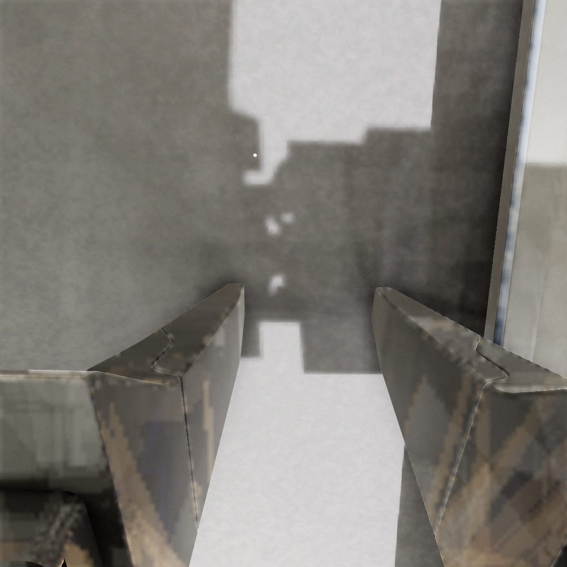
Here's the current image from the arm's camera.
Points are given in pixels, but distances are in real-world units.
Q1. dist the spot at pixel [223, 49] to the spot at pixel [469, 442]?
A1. 10.4 cm.

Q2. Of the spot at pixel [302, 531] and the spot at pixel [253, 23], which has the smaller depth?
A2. The spot at pixel [253, 23].

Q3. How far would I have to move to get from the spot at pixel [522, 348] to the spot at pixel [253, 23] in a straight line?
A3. 10.2 cm.

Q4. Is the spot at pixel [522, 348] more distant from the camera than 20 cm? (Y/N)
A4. N.

